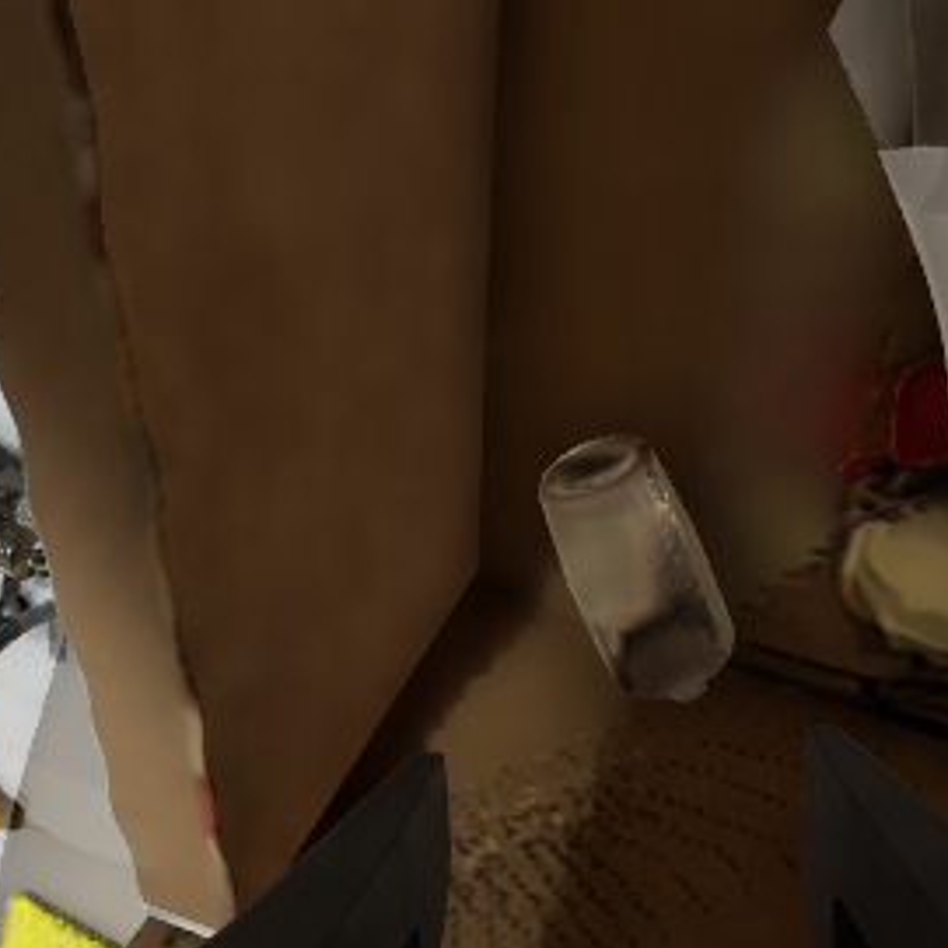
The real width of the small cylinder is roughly 17 mm.
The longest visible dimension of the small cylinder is 40 mm.
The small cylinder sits 129 mm from the camera.
